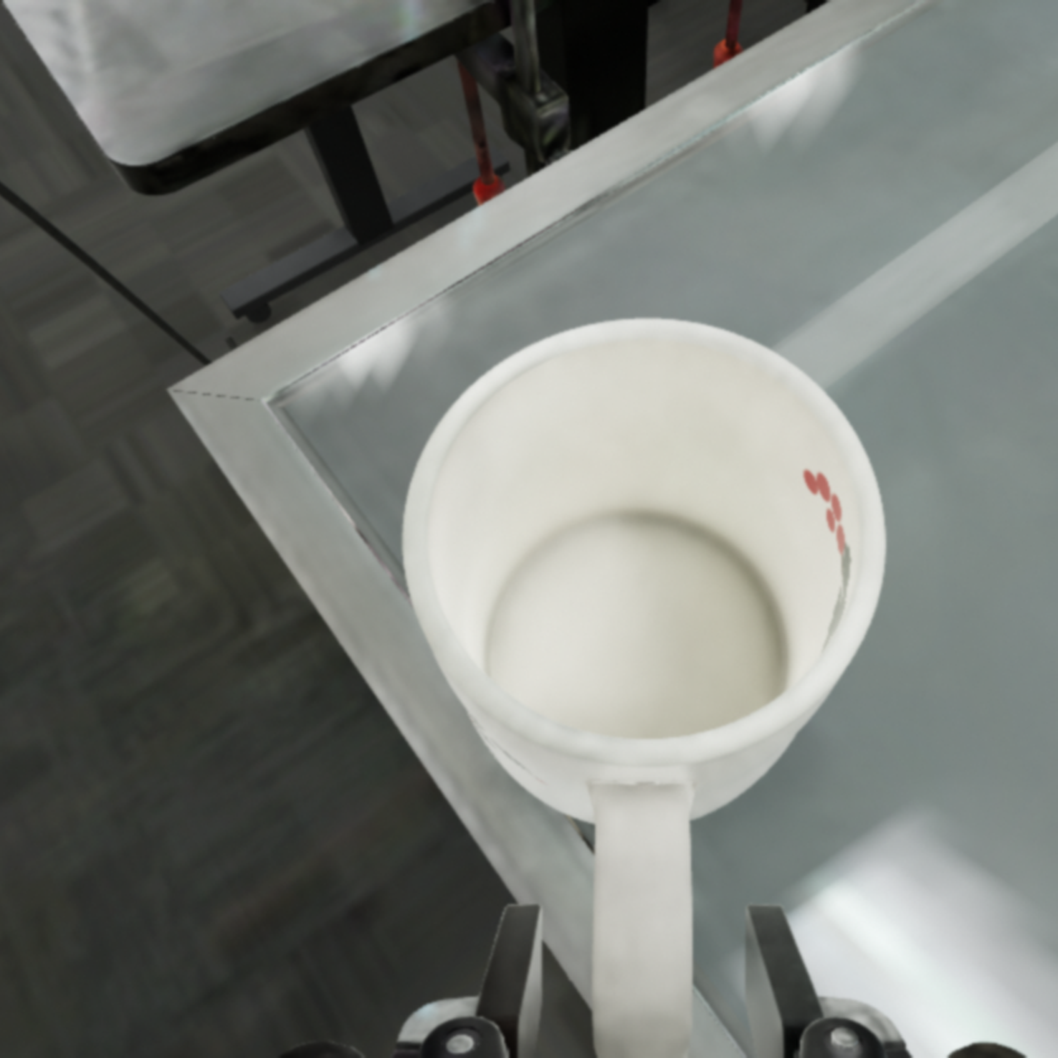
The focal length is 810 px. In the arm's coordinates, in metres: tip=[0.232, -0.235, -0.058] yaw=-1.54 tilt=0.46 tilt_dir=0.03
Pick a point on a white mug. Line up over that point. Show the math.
White mug: pixel (590, 529)
Where the gripper would land: (641, 940)
Gap right in the image ~ -0.013 m
Gap up in the image ~ 0.111 m
Image right, in the arm's axes = (cos(yaw), sin(yaw)) = (cos(-1.54), sin(-1.54)) = (0.031, -1.000)
Image up, in the arm's axes = (-sin(yaw), cos(yaw)) = (1.000, 0.031)
Move = gap right * image right + gap up * image up = -0.013 * (0.031, -1.000) + 0.111 * (1.000, 0.031) = (0.111, 0.016) m
Target = tip + move = (0.232, -0.235) + (0.111, 0.016) = (0.343, -0.219) m
Distance to move = sqrt(0.111**2 + 0.016**2) = 0.112 m
Lined up before the move (within 0.02 m)? 0.112 >= 0.02, so no
